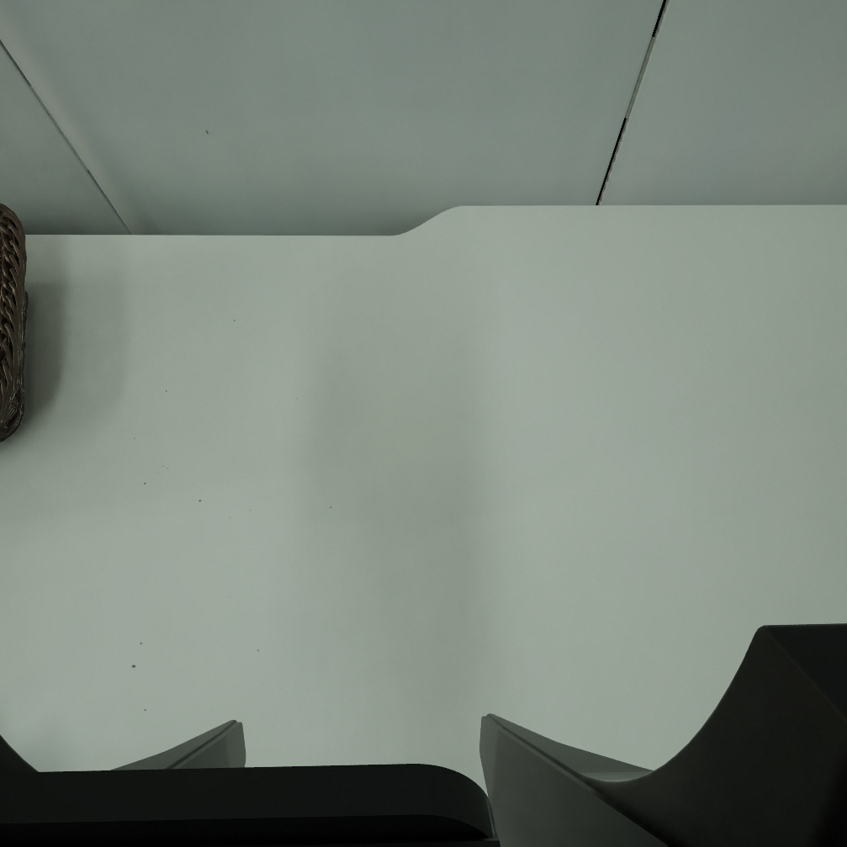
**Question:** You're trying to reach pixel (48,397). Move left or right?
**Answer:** left

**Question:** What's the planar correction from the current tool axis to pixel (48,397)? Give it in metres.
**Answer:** left: 0.229 metres, then down: 0.063 metres

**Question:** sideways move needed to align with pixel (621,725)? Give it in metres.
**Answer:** right: 0.145 metres

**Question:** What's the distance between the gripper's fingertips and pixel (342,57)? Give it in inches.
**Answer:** 15.1 inches

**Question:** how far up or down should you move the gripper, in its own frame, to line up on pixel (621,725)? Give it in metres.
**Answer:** down: 0.181 metres

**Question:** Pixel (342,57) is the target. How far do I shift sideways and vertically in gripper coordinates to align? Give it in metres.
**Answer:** left: 0.008 metres, then up: 0.165 metres

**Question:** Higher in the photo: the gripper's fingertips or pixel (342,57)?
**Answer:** pixel (342,57)

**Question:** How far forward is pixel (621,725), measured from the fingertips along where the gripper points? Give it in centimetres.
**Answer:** 15.2 centimetres

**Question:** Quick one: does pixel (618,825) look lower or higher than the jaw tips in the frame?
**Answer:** lower

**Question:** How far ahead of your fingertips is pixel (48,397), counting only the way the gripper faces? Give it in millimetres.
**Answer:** 337 millimetres

